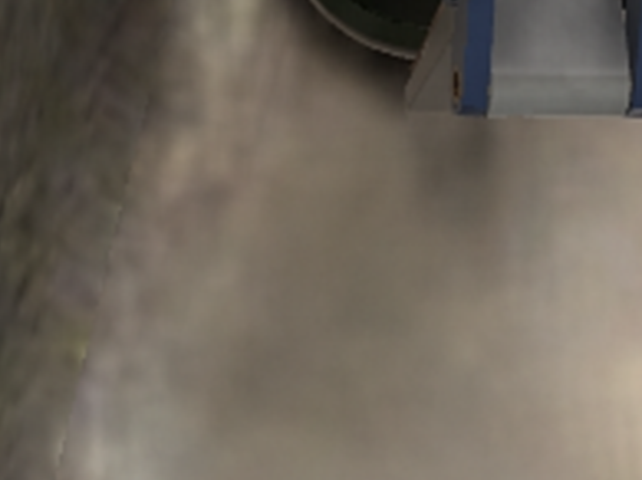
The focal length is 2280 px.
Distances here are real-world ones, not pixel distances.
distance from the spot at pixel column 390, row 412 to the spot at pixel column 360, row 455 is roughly 1.0cm
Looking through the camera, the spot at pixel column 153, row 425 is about 41.7cm away.
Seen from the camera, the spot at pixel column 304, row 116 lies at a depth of 43.7cm.
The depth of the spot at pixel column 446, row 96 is 40.9cm.
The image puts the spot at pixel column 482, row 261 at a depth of 42.9cm.
